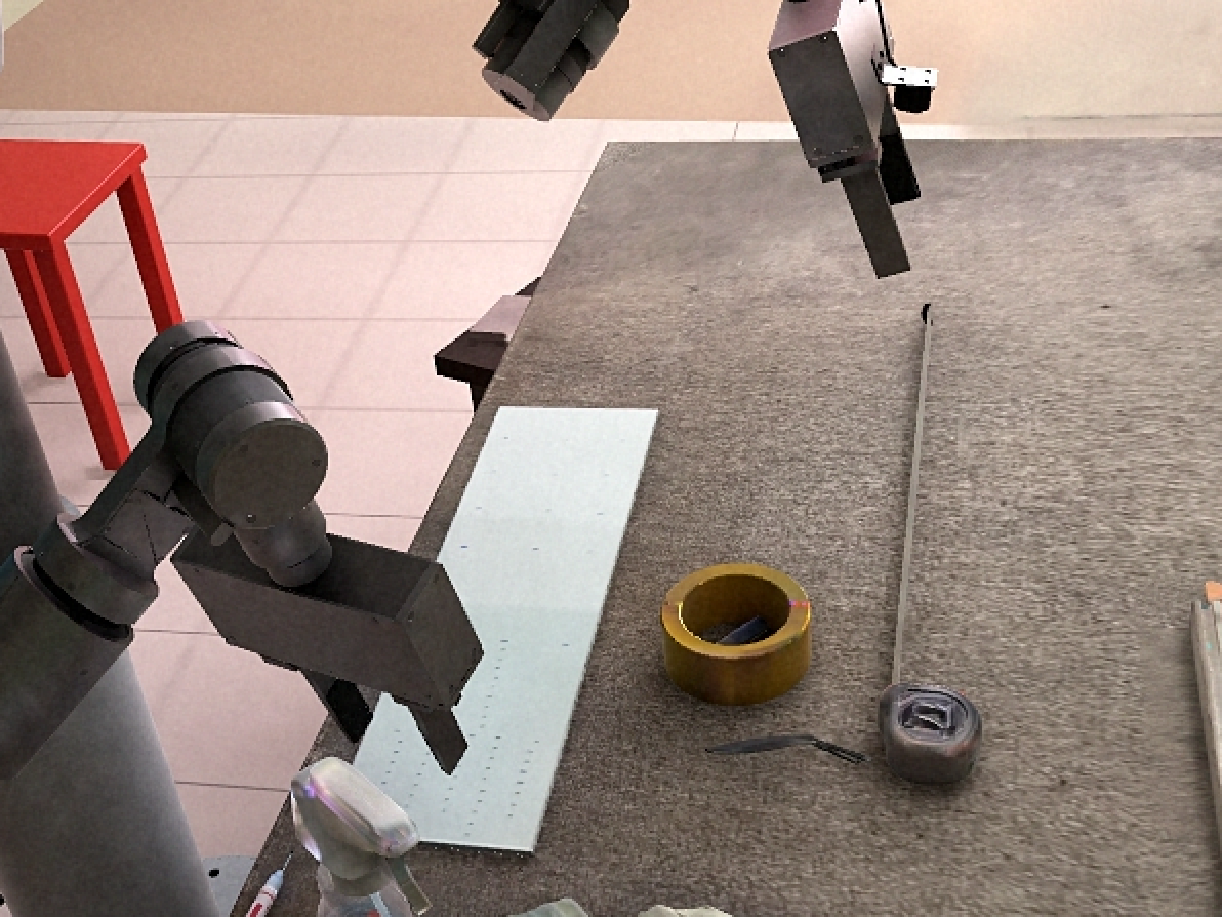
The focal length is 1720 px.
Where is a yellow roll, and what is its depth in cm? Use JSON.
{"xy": [759, 682], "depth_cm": 117.6}
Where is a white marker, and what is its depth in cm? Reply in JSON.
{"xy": [261, 909], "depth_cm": 108.8}
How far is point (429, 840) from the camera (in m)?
1.121
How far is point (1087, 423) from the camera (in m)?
1.394
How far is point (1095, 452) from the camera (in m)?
1.363
